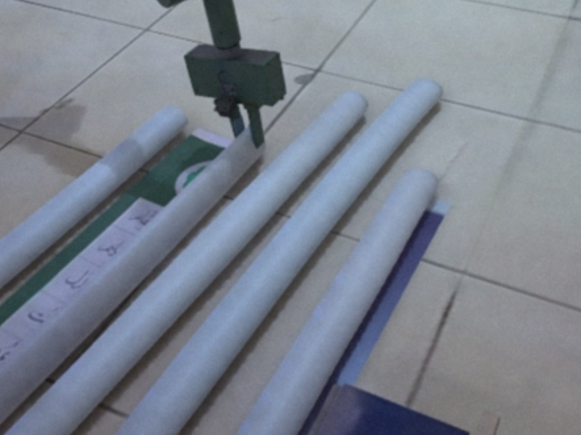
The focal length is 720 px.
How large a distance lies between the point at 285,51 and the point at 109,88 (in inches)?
14.36

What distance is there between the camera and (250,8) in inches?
63.64

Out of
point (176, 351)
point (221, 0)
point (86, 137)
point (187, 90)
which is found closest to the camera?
point (176, 351)

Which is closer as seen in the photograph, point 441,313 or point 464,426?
point 464,426

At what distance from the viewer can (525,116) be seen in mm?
1304

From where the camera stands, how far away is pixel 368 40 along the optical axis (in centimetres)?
150.8

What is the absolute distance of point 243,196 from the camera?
42.60 inches

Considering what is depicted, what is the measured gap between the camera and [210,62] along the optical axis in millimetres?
1107

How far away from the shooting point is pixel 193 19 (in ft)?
5.20

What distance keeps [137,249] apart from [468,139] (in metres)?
0.61

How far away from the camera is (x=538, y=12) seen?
1583 millimetres

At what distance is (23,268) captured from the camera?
102.1 centimetres

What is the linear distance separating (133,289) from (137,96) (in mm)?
494

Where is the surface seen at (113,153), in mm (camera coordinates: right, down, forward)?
(-290, -106, 1166)

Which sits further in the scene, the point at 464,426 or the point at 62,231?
the point at 62,231

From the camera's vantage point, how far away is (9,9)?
5.347ft

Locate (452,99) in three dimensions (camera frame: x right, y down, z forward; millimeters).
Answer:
(300, -219, 1346)

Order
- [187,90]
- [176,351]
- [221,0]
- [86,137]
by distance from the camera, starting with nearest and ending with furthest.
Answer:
[176,351] < [221,0] < [86,137] < [187,90]

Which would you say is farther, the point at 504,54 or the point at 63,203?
the point at 504,54

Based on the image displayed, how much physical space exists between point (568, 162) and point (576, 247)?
20.2cm

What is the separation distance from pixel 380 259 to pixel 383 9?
804 millimetres

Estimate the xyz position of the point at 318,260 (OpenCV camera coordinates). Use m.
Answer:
(0.041, 0.063, 1.047)

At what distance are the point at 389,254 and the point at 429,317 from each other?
10.2 centimetres
